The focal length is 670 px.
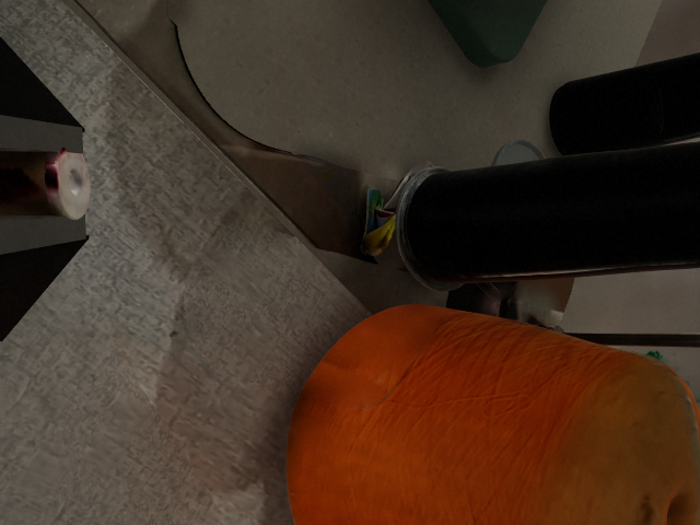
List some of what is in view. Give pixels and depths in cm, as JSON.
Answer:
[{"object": "tall black thread cone", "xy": [528, 234], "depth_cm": 34.6}, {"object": "folded multicoloured scrap", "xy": [383, 235], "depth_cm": 40.8}]

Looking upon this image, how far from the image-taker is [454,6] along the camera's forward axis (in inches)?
18.98

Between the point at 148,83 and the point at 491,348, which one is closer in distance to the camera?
the point at 491,348

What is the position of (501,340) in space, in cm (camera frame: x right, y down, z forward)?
(7.2, 3.7, 31.7)

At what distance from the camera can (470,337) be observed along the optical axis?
12.85 inches

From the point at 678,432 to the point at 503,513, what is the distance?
8.3 cm

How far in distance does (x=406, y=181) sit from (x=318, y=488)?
0.685 feet

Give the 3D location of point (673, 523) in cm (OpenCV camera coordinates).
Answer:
(13.4, 10.8, 27.7)

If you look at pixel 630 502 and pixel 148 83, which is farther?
pixel 148 83

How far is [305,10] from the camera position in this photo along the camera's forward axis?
415mm

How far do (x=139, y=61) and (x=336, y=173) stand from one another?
0.138 meters

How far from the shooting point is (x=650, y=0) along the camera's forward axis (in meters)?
0.735

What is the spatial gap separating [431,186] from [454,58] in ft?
0.509

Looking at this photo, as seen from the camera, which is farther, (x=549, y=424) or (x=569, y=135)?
(x=569, y=135)

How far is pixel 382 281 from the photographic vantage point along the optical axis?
0.449 m

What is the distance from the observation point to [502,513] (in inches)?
10.06

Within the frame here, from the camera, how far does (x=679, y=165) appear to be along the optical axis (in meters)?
0.297

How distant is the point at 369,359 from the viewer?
13.29 inches
